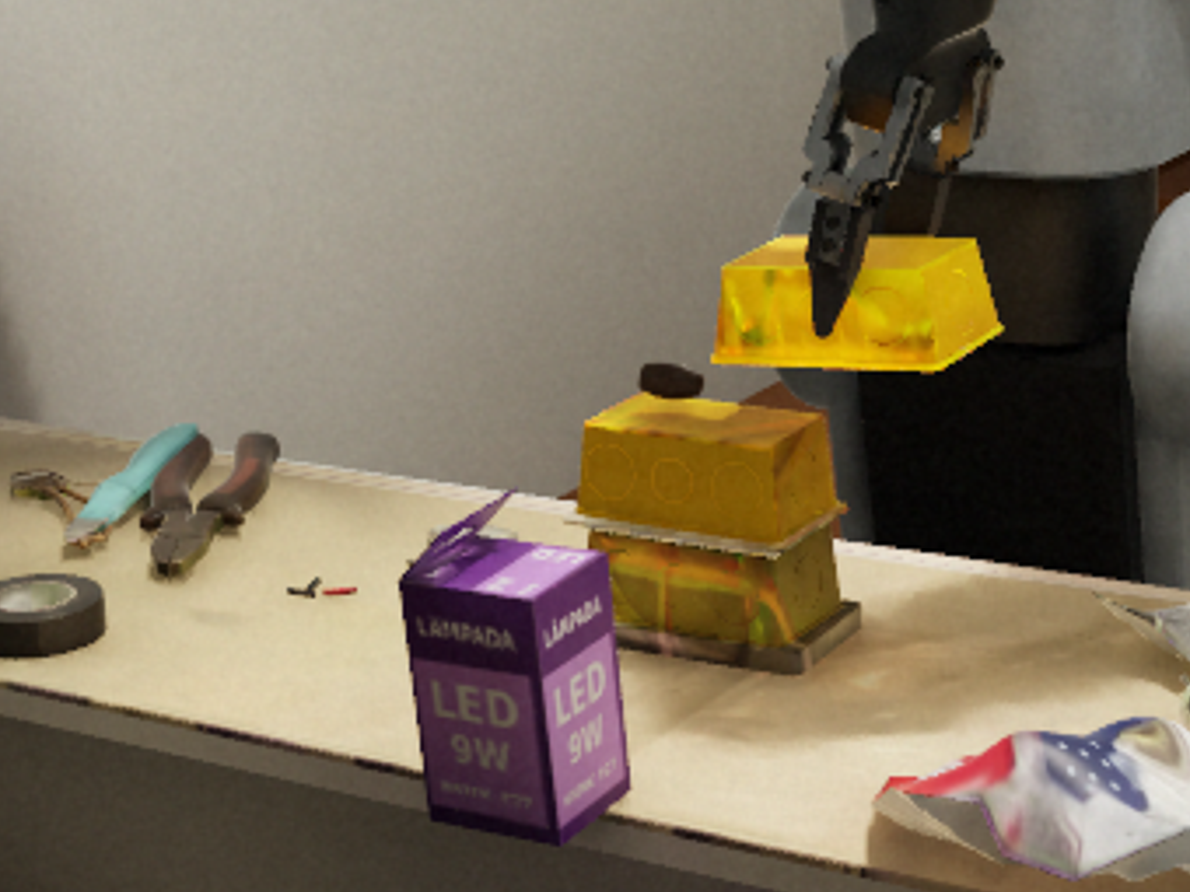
Quick check: the purple bulb carton @ (491,673) wider than 10cm? Write 1 for yes and 0 for no. 0
i need the depth for the purple bulb carton @ (491,673)
Use cm. Number only. 104.5
length the purple bulb carton @ (491,673) please
Use cm. Number only. 13.1
